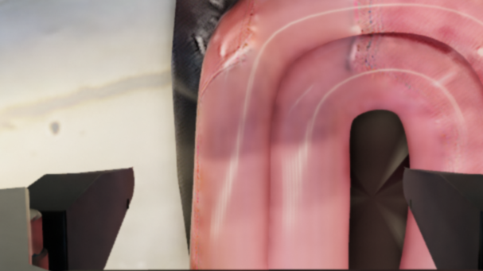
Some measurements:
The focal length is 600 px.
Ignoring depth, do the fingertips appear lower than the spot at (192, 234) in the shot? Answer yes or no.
No.
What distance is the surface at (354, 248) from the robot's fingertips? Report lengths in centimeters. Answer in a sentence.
The gap between the jaw tips and the surface at (354, 248) is about 5.1 centimeters.
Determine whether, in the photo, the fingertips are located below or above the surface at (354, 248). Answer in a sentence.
The fingertips appear above the surface at (354, 248) in the photo.
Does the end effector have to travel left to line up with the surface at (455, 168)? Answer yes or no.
no
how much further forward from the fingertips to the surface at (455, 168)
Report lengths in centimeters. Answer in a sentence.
The approach-axis offset between the TCP and the surface at (455, 168) is 1.4 centimeters.
